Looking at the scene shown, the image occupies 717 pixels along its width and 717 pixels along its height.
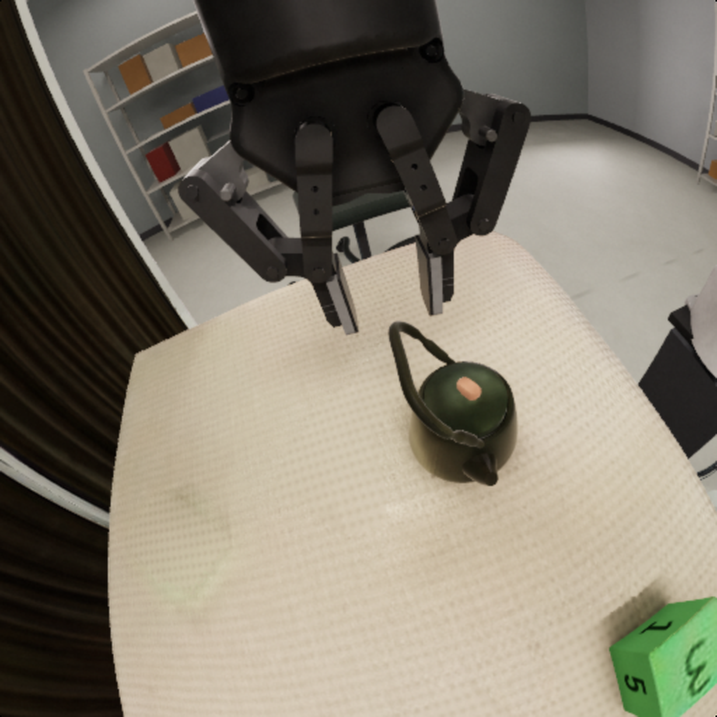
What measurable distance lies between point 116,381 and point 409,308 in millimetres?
760

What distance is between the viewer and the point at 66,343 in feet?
1.947

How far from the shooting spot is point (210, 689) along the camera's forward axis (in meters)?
0.185

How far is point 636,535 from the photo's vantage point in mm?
199

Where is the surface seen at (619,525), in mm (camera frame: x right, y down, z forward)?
(218, 140, 210)

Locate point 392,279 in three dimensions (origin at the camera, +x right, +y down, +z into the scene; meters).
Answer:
(0.047, -0.107, 0.463)

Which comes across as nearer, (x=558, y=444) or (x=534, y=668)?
(x=534, y=668)

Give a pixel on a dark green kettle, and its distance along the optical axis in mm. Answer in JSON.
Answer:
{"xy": [446, 446], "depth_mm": 244}

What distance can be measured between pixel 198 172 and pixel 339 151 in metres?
0.052

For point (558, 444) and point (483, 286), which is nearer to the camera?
point (558, 444)

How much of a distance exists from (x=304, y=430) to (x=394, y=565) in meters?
0.159

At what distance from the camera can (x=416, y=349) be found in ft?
1.240

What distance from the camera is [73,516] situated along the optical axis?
59.3cm

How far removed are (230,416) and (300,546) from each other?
0.565 feet

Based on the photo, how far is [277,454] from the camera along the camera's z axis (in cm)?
33.1

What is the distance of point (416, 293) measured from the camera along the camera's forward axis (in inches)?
17.15

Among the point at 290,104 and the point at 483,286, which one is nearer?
the point at 290,104

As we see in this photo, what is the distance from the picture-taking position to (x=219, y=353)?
0.446 meters
